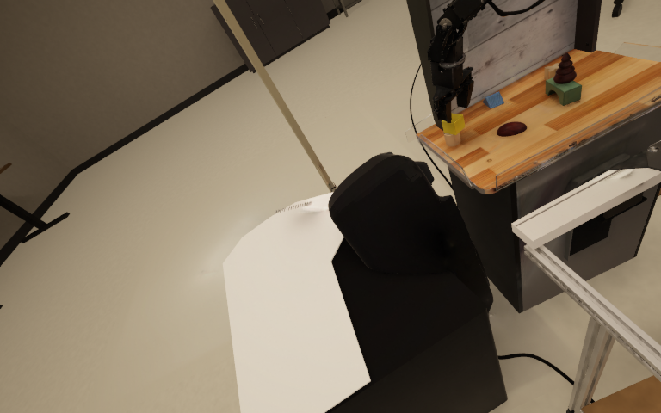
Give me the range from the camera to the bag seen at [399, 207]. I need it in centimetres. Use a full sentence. The distance between the camera and the bag seen at [399, 207] comes out to 47.4 centimetres.
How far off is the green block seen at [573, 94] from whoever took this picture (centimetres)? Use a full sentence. From the viewpoint of this photo, the green block seen at [573, 94] is 55.0 centimetres away.
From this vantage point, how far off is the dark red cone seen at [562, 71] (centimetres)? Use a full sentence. From the viewpoint of this photo, the dark red cone seen at [562, 71] is 54.9 centimetres away.
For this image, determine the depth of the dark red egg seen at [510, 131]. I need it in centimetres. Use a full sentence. The dark red egg seen at [510, 131] has a depth from the camera of 57.0 centimetres.
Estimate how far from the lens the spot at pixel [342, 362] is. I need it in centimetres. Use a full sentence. From where the picture was taken, the spot at pixel [342, 362] is about 47.0 centimetres away.
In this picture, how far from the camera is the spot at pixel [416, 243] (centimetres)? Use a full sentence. In this image, the depth of the spot at pixel [416, 243] is roughly 48.8 centimetres.
